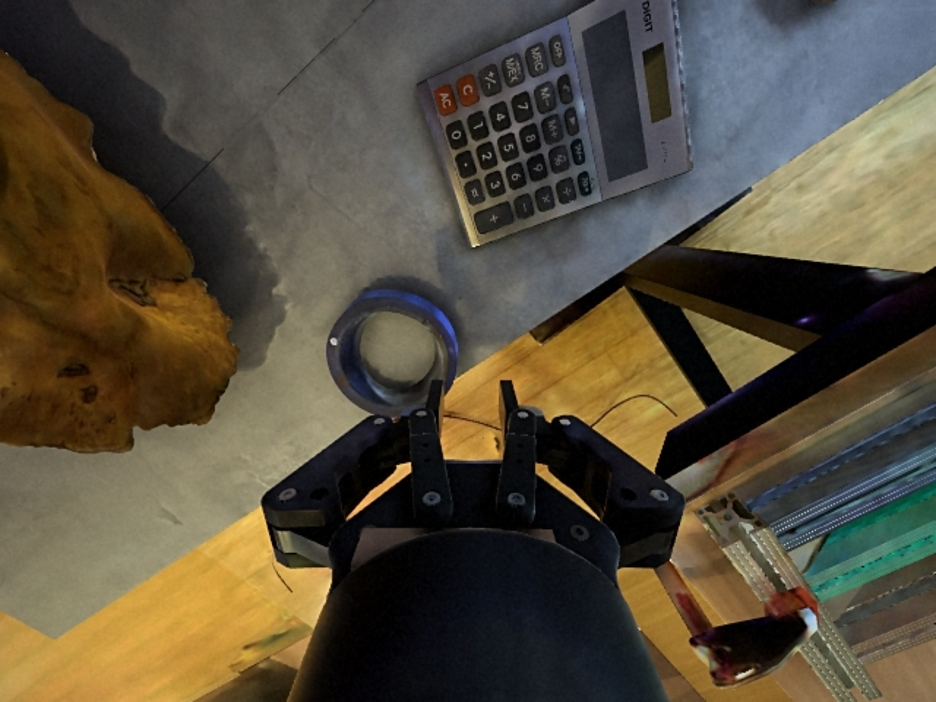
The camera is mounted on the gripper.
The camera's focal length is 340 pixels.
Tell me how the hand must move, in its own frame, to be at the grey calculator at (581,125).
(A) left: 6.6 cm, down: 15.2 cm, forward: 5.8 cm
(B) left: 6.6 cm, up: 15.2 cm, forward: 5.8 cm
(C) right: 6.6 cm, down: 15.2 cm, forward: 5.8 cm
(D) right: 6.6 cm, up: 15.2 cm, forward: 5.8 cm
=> D
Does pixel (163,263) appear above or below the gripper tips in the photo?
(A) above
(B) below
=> A
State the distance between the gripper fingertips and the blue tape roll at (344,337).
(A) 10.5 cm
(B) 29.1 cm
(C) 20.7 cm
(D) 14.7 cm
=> A
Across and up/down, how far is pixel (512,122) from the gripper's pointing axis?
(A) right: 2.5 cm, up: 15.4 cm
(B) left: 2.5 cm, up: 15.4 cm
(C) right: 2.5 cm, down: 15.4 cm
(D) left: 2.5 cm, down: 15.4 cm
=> A
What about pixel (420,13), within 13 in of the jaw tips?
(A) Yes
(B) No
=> A
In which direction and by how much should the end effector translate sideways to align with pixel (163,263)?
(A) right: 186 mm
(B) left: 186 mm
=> B
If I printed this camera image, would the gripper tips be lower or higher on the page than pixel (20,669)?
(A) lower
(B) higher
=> B
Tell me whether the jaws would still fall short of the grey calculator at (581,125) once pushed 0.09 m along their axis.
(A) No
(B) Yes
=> A
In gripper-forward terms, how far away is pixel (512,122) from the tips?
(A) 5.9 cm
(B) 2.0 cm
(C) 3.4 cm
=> A
